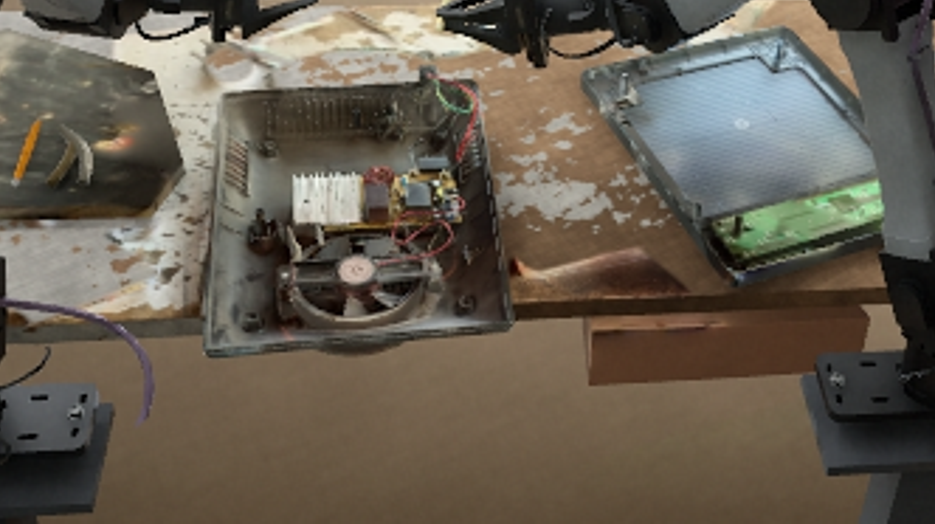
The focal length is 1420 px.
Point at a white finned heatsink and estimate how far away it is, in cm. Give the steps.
Position in the image: (328, 209)
Opposite edges: (295, 199), (458, 189)
Apparent size = √((458 − 295)² + (199 − 189)²) = 163 px
Real size ≈ 15.8 cm
Depth = focal length × real size ÷ apparent size = 1420 × 15.8 ÷ 163 = 137.6 cm
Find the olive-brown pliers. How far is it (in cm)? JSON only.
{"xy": [88, 164], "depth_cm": 140.3}
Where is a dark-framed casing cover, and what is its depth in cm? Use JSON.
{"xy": [798, 156], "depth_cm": 151.9}
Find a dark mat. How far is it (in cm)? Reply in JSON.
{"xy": [49, 74], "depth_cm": 153.3}
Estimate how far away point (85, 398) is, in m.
1.16
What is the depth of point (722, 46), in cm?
166.4
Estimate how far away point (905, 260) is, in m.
1.15
